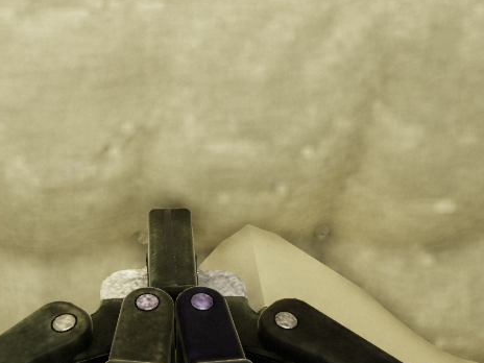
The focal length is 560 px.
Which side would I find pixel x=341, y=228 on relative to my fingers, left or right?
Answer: right
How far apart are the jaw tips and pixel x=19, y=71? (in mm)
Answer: 66
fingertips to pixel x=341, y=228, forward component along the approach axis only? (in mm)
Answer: 11
